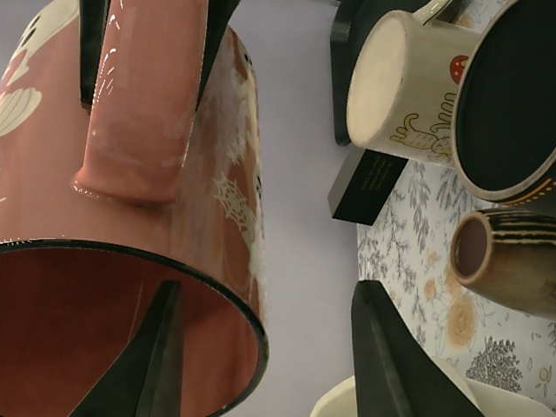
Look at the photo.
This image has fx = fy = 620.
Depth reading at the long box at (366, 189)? 65.5 cm.
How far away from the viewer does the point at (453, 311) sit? 50.8 cm.
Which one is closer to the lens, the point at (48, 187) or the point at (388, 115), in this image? The point at (48, 187).
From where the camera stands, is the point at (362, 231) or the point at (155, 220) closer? The point at (155, 220).
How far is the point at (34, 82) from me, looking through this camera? 16.0 cm.
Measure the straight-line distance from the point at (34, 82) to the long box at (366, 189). 51.9 cm.
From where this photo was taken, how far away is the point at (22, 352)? 18.4 cm.
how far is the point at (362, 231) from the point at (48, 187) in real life 60.3 cm.
